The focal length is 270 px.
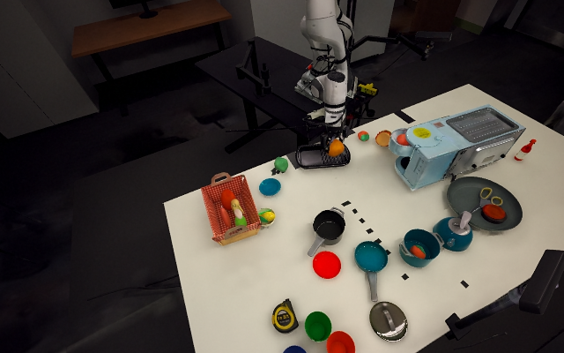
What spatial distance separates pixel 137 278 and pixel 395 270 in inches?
63.88

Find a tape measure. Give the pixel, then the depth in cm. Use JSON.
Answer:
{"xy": [283, 317], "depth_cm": 81.9}

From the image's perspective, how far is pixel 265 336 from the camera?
0.831 metres

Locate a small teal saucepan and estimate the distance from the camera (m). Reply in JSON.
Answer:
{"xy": [371, 251], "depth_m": 0.979}

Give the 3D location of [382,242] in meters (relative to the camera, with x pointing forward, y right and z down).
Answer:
(1.002, 0.378, 0.246)

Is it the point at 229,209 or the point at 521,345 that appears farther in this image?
the point at 521,345

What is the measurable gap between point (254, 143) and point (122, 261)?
1.410m

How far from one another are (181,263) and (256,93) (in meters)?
1.084

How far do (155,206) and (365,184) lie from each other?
169.3 centimetres

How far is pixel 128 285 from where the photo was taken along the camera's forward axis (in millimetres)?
1743

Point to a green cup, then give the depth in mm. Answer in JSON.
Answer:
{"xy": [317, 330], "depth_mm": 829}

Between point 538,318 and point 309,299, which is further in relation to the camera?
point 538,318

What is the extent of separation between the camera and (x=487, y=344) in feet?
4.607

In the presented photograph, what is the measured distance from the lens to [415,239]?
987 millimetres

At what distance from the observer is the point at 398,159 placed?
1203 mm

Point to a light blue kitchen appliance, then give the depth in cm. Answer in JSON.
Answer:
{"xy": [433, 139], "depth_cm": 103.4}

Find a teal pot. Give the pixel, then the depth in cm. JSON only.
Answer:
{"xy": [430, 249], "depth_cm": 95.2}

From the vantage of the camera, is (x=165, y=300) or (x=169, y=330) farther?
(x=165, y=300)

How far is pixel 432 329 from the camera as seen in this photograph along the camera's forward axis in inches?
31.94

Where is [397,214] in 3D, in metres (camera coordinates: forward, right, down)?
(1.074, 0.465, 0.150)

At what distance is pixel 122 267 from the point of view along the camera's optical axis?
5.984 ft

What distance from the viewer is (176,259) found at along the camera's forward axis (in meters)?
1.015

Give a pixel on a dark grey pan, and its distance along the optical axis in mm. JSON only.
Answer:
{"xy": [469, 197], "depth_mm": 1096}
